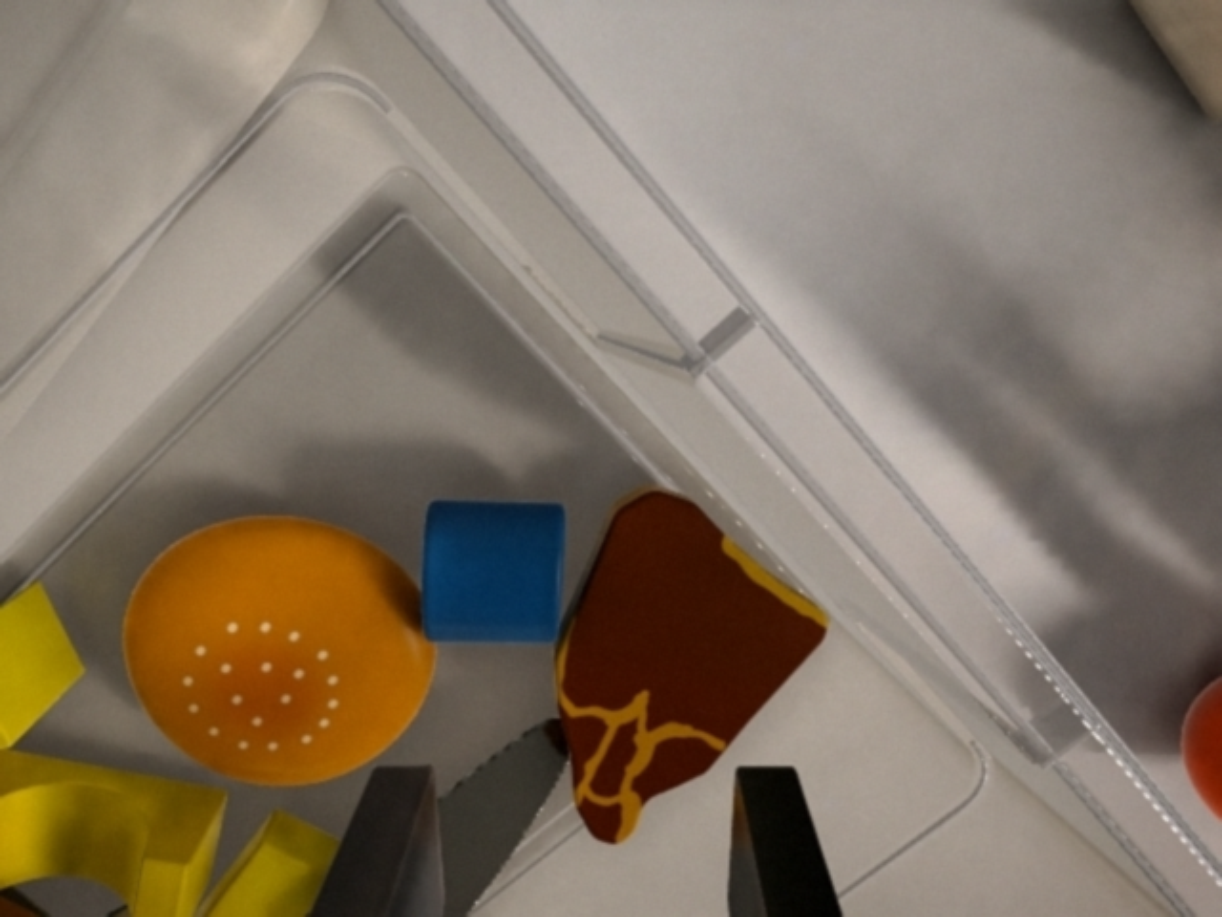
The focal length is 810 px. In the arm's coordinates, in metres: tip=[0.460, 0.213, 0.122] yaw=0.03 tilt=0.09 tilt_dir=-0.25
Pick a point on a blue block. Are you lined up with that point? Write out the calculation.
Blue block: at (476, 562)
Going straight down, the gripper lands at: (564, 521)
Gap right in the picture: about -0.020 m
Gap up in the picture: about 0.000 m
Picture right, in the arm's axes = (cos(yaw), sin(yaw)) = (cos(0.03), sin(0.03)) = (1.000, 0.030)
Picture up, in the arm's axes = (-sin(yaw), cos(yaw)) = (-0.030, 1.000)
Move = gap right * picture right + gap up * picture up = -0.020 * (1.000, 0.030) + 0.000 * (-0.030, 1.000) = (-0.020, -0.001) m
Target = tip + move = (0.460, 0.213) + (-0.020, -0.001) = (0.440, 0.212) m
Distance to move = sqrt((-0.020)^2 + (-0.001)^2) = 0.02002 m
Lined up (within 0.02 m)? 0.02002 >= 0.02, so no
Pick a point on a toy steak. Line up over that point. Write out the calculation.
Toy steak: at (682, 642)
Going straight down, the gripper lands at: (564, 521)
Gap right in the picture: about 0.027 m
Gap up in the picture: about -0.028 m
Picture right, in the arm's axes = (cos(yaw), sin(yaw)) = (cos(0.03), sin(0.03)) = (1.000, 0.030)
Picture up, in the arm's axes = (-sin(yaw), cos(yaw)) = (-0.030, 1.000)
Move = gap right * picture right + gap up * picture up = 0.027 * (1.000, 0.030) + (-0.028) * (-0.030, 1.000) = (0.028, -0.027) m
Target = tip + move = (0.460, 0.213) + (0.028, -0.027) = (0.488, 0.186) m
Distance to move = sqrt(0.028^2 + (-0.027)^2) = 0.039 m
Lined up before the move (within 0.02 m)? 0.039 >= 0.02, so no
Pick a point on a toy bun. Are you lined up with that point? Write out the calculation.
Toy bun: at (298, 618)
Going straight down, the gripper lands at: (564, 521)
Gap right in the picture: about -0.060 m
Gap up in the picture: about -0.015 m
Picture right, in the arm's axes = (cos(yaw), sin(yaw)) = (cos(0.03), sin(0.03)) = (1.000, 0.030)
Picture up, in the arm's axes = (-sin(yaw), cos(yaw)) = (-0.030, 1.000)
Move = gap right * picture right + gap up * picture up = -0.060 * (1.000, 0.030) + (-0.015) * (-0.030, 1.000) = (-0.060, -0.017) m
Target = tip + move = (0.460, 0.213) + (-0.060, -0.017) = (0.400, 0.196) m
Distance to move = sqrt((-0.060)^2 + (-0.017)^2) = 0.062 m
Lined up (within 0.02 m)? 0.062 >= 0.02, so no
